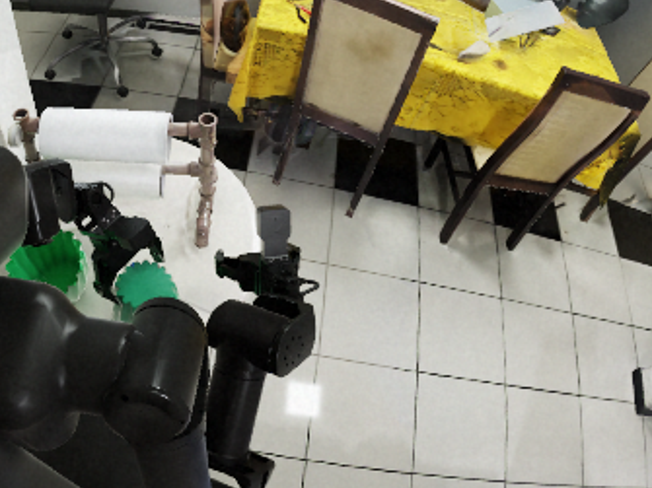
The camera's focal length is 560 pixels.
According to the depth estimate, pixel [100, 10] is 2191 millimeters from the camera.
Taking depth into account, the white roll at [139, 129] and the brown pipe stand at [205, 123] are 121 millimeters apart.
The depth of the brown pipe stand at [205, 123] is 974 millimeters.
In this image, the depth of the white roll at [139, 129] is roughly 926 millimeters.
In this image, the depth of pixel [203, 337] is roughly 571 millimeters.
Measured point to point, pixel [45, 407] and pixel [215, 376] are 295 millimeters apart.
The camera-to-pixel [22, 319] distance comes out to 456 millimeters.
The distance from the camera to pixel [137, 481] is 1418 millimeters.
